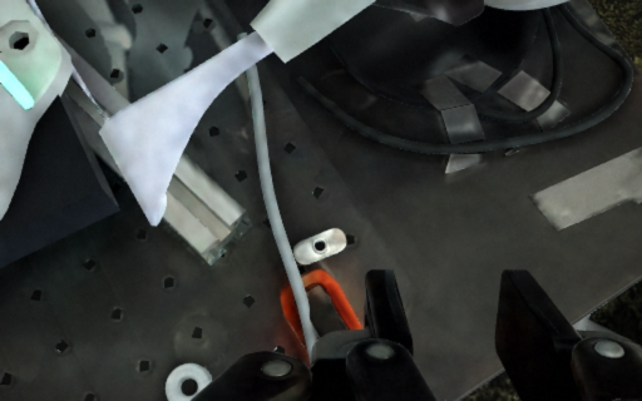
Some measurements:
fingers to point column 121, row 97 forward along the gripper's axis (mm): 151
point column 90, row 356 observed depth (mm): 297
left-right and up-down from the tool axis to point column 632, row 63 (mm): right by 128; up by 35
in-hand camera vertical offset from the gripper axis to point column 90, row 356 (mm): down by 76
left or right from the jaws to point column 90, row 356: left
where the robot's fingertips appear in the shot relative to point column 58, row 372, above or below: above
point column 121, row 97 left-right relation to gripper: left
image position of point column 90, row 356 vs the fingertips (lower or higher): lower
